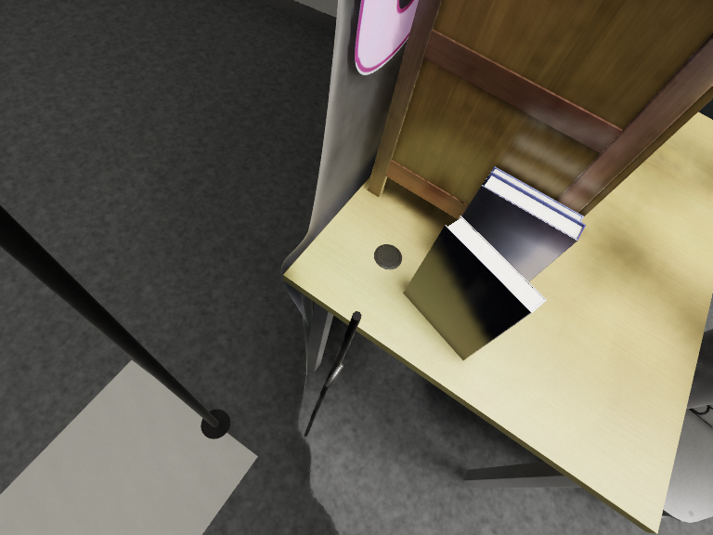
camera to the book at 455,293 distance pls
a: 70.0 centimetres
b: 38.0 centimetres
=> a
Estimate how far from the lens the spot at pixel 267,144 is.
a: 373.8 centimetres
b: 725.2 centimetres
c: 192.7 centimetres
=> c
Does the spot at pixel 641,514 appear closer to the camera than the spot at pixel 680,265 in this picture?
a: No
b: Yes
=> b
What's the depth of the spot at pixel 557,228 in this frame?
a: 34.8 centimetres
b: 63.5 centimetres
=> b
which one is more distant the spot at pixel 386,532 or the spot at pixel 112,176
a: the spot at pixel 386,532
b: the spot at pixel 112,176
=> b
